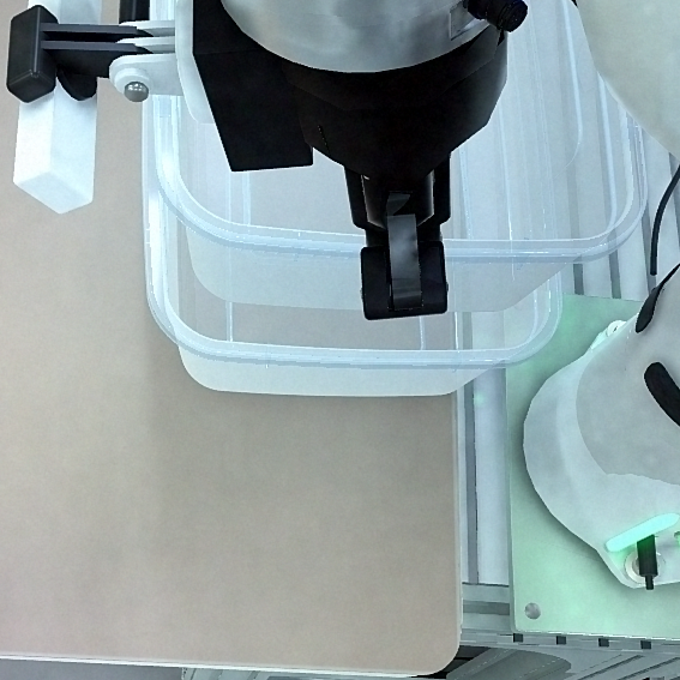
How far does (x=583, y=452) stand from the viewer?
73.3 cm

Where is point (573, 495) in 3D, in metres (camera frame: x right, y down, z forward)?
(0.153, 0.102, 0.758)

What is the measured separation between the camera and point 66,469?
618 mm

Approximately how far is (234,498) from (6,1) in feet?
1.159

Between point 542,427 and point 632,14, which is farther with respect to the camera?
point 542,427

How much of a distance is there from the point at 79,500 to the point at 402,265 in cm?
30.7

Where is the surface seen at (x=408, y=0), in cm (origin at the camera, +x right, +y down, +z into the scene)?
(1.6, -8.1, 27.6)

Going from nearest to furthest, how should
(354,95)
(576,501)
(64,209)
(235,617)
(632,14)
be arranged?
(632,14), (354,95), (64,209), (235,617), (576,501)

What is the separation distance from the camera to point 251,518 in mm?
624

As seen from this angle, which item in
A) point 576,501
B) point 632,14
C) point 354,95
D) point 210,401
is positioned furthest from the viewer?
point 576,501

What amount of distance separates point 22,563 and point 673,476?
1.216 feet

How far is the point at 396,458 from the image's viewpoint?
65.3 cm

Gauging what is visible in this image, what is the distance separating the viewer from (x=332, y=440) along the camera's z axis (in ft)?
2.134

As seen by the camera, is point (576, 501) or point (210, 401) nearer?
point (210, 401)

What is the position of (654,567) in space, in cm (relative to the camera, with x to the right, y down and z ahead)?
(19.8, 14.4, 73.3)

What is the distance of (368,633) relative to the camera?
24.03 inches

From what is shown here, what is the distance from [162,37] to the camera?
345 mm

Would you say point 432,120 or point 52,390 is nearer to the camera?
point 432,120

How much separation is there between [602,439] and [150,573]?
0.285 metres

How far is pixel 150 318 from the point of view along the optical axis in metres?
0.662

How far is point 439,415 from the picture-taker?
0.668 metres

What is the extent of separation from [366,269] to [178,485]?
0.940 feet

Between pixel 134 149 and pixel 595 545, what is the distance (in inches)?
15.48
